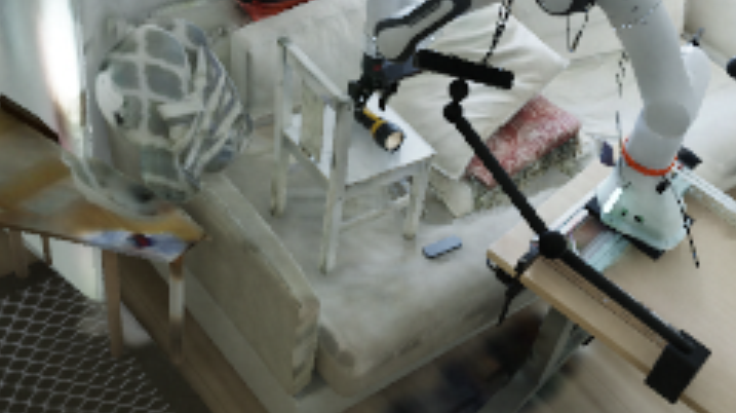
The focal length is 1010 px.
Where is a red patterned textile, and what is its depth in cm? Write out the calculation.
Position in the image: (512, 140)
Opposite edges: (517, 112), (560, 169)
Size in pixels = sqrt((560 - 517)**2 + (169 - 112)**2) = 71 px
Actual size ~ 20.2 cm
Distance from the camera = focal length * actual size / size in pixels = 1010 * 20.2 / 71 = 287.4 cm
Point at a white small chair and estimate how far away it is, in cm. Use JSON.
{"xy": [337, 137], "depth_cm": 221.6}
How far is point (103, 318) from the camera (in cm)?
272.8
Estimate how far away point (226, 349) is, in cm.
265.0
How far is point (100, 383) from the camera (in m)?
2.603
